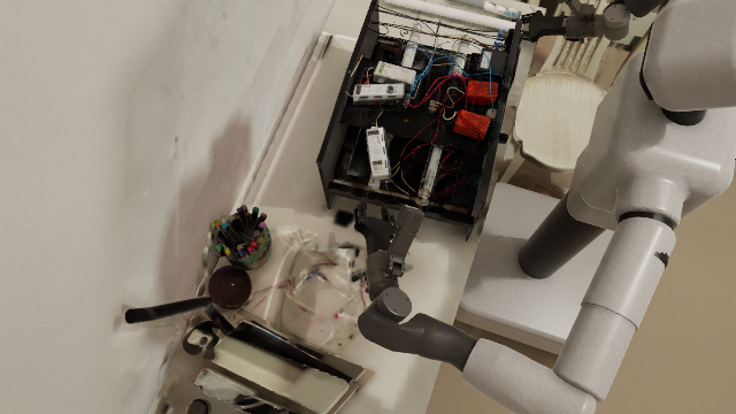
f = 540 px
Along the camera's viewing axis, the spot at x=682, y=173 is 877 millimeters out.
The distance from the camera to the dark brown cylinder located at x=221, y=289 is 1206 millimeters.
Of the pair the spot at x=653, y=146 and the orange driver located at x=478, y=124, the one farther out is the orange driver located at x=478, y=124.
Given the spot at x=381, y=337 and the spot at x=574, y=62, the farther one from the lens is the spot at x=574, y=62.
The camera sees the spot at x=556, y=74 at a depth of 1876 millimeters.
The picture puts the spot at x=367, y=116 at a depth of 1194 millimeters.
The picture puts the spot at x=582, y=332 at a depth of 835 millimeters.
